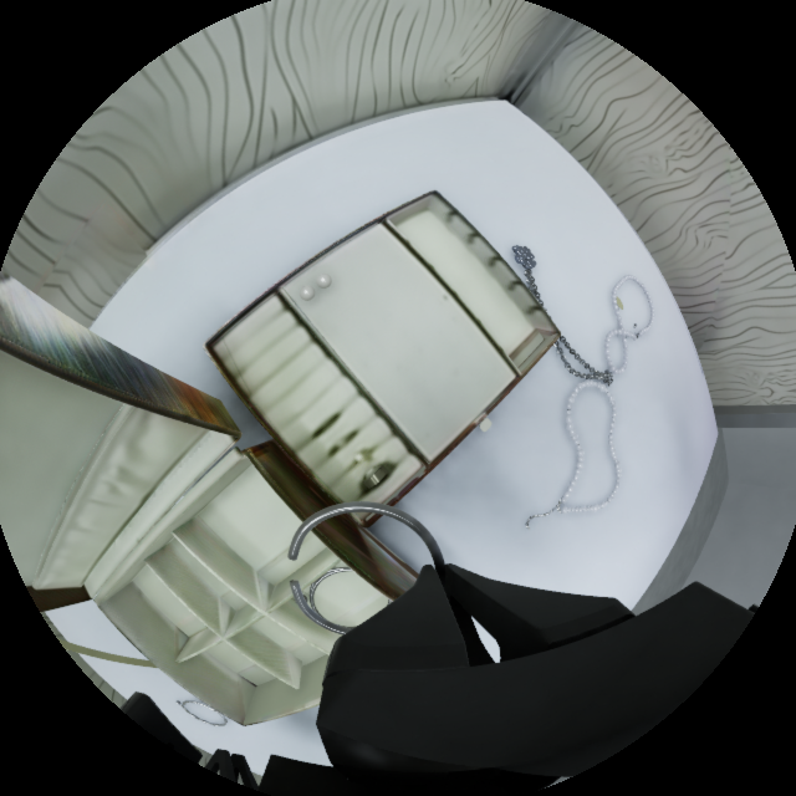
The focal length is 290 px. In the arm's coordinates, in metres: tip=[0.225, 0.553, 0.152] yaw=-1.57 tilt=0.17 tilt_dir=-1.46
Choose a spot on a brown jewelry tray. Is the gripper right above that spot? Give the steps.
Brown jewelry tray: pixel (418, 302)
Spot straight below the gripper: (393, 501)
Gap right in the image ≈ 0.011 m
Gap up in the image ≈ 0.139 m
Image right, in the arm's axes = (cos(yaw), sin(yaw)) = (cos(-1.57), sin(-1.57)) = (0.001, -1.000)
Image up, in the arm's axes = (-sin(yaw), cos(yaw)) = (1.000, 0.001)
Move = gap right × image right + gap up × image up = 0.011 × (0.001, -1.000) + 0.139 × (1.000, 0.001) = (0.139, -0.011) m
New position = tip + move = (0.225, 0.553) + (0.139, -0.011) = (0.364, 0.542) m
Distance to move = √(0.139² + (-0.011)²) = 0.139 m
Lined up (within 0.02 m)? 0.139 ≥ 0.02, so no
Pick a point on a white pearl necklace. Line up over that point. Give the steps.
White pearl necklace: pixel (610, 363)
Spot straight below the gripper: (393, 501)
Gap right in the image ≈ 0.226 m
Gap up in the image ≈ 0.115 m
Image right, in the arm's axes = (cos(yaw), sin(yaw)) = (cos(-1.57), sin(-1.57)) = (0.001, -1.000)
Image up, in the arm's axes = (-sin(yaw), cos(yaw)) = (1.000, 0.001)
Move = gap right × image right + gap up × image up = 0.226 × (0.001, -1.000) + 0.115 × (1.000, 0.001) = (0.115, -0.226) m
New position = tip + move = (0.225, 0.553) + (0.115, -0.226) = (0.340, 0.327) m
Distance to move = √(0.115² + (-0.226)²) = 0.254 m
Already lined up (within 0.02 m)? 0.254 ≥ 0.02, so no
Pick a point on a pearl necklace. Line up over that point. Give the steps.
Pearl necklace: pixel (570, 401)
Spot straight below the gripper: (393, 501)
Gap right in the image ≈ 0.161 m
Gap up in the image ≈ 0.075 m
Image right, in the arm's axes = (cos(yaw), sin(yaw)) = (cos(-1.57), sin(-1.57)) = (0.001, -1.000)
Image up, in the arm's axes = (-sin(yaw), cos(yaw)) = (1.000, 0.001)
Move = gap right × image right + gap up × image up = 0.161 × (0.001, -1.000) + 0.075 × (1.000, 0.001) = (0.075, -0.161) m
New position = tip + move = (0.225, 0.553) + (0.075, -0.161) = (0.300, 0.392) m
Distance to move = √(0.075² + (-0.161)²) = 0.178 m
Already lined up (within 0.02 m)? 0.178 ≥ 0.02, so no
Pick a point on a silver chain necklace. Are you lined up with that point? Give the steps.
Silver chain necklace: pixel (607, 374)
Spot straight below the gripper: (393, 501)
Gap right in the image ≈ 0.220 m
Gap up in the image ≈ 0.102 m
Image right, in the arm's axes = (cos(yaw), sin(yaw)) = (cos(-1.57), sin(-1.57)) = (0.001, -1.000)
Image up, in the arm's axes = (-sin(yaw), cos(yaw)) = (1.000, 0.001)
Move = gap right × image right + gap up × image up = 0.220 × (0.001, -1.000) + 0.102 × (1.000, 0.001) = (0.102, -0.220) m
New position = tip + move = (0.225, 0.553) + (0.102, -0.220) = (0.327, 0.333) m
Distance to move = √(0.102² + (-0.220)²) = 0.242 m
Lined up (within 0.02 m)? 0.242 ≥ 0.02, so no
